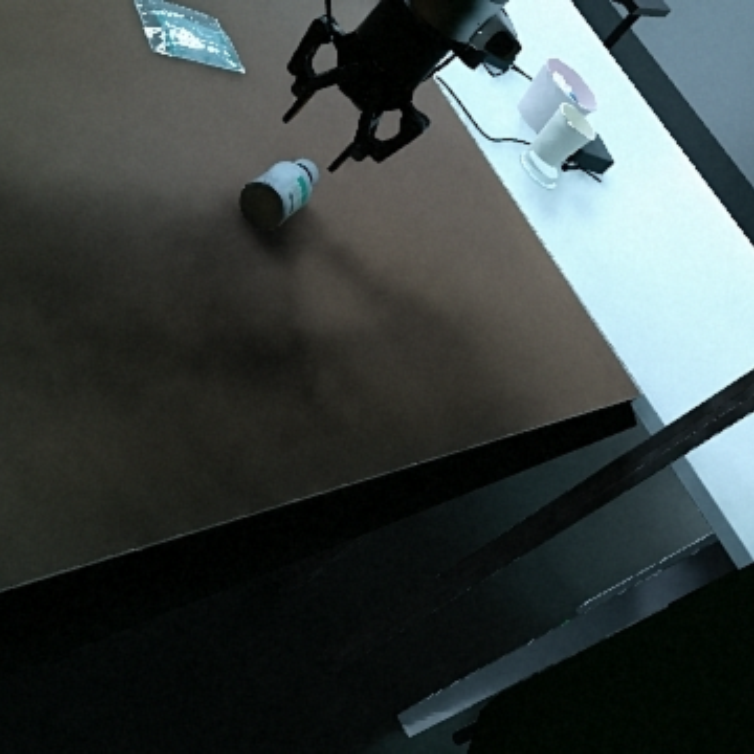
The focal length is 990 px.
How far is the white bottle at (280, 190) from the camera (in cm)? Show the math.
Actual size ≈ 7.8 cm
Edge pixels: (245, 219), (306, 169)
Apparent size = √((306 - 245)² + (219 - 169)²) = 79 px
Distance from the camera = focal length · actual size / apparent size = 990 · 7.8 / 79 = 97.7 cm
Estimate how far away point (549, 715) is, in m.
0.934
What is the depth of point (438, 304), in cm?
106.2
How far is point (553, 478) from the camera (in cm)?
234.6
